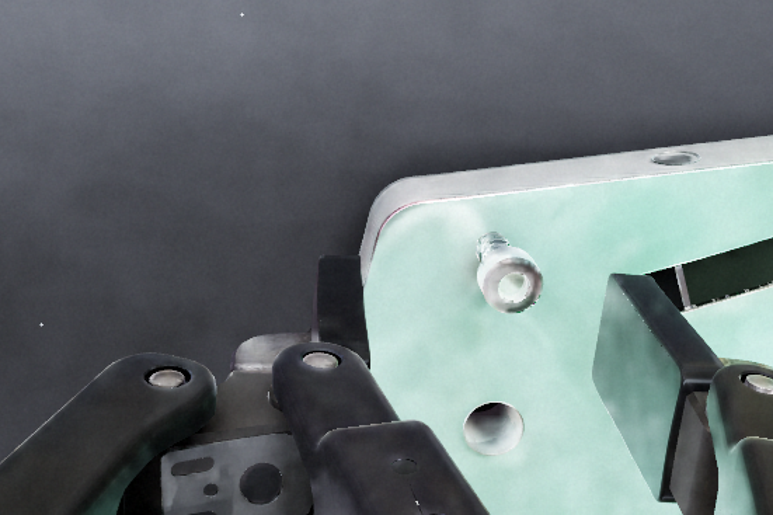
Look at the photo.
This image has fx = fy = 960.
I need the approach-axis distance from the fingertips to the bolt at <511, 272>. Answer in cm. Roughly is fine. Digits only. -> 2
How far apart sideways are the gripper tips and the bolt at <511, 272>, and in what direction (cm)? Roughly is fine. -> 1 right
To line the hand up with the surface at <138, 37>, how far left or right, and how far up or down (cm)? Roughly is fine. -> 7 left, 4 up
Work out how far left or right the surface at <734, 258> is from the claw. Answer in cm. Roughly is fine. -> 7 right
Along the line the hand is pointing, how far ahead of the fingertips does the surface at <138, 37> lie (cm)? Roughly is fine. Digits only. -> 6
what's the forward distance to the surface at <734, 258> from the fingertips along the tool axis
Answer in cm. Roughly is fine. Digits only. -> 5
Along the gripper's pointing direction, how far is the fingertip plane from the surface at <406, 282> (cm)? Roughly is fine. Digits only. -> 4
